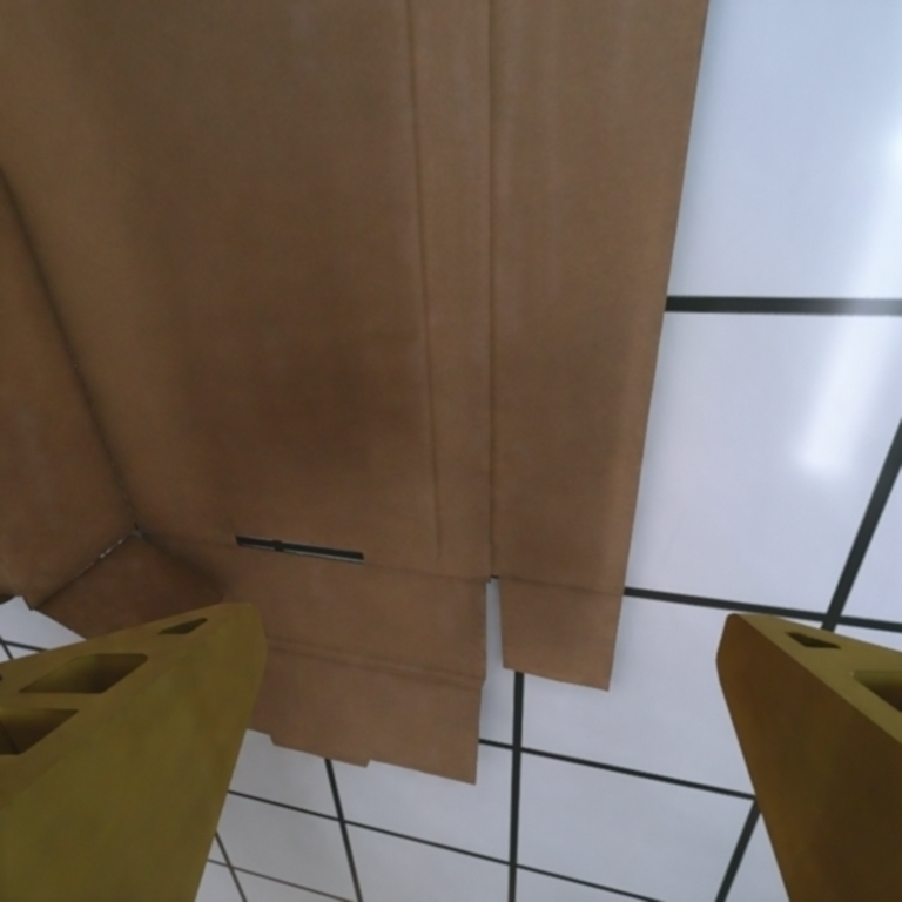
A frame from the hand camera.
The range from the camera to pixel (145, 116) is fifteen centimetres.
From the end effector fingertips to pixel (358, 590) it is thirteen centimetres.
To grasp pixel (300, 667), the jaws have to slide left.
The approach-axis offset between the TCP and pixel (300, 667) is ten centimetres.
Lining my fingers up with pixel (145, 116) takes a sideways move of ten centimetres left.
